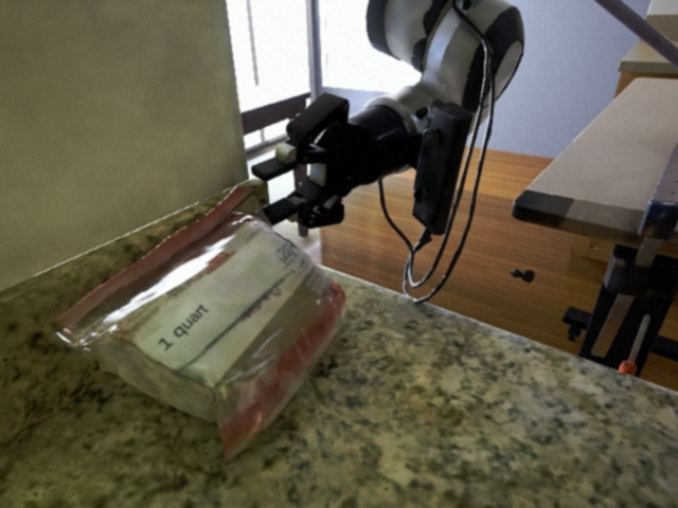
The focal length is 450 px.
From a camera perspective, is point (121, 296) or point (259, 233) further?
point (259, 233)

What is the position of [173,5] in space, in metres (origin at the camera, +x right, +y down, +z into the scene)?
(-0.125, -0.186, 0.330)

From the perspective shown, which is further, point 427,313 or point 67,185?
point 427,313

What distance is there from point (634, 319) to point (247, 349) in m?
0.65

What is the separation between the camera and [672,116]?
3.428ft

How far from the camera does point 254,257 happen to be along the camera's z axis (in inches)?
13.85

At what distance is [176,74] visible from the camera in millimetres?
347

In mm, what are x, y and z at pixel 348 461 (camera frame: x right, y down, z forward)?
(5, 133, 286)

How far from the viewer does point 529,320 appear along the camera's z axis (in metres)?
1.84

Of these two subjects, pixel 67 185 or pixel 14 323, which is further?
pixel 67 185

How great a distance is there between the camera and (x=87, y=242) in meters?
0.32

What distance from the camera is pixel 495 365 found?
1.177ft

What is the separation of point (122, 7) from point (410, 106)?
0.936ft

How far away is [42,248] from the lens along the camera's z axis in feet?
0.98

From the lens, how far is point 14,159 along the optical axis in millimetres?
269

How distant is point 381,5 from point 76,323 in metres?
0.44
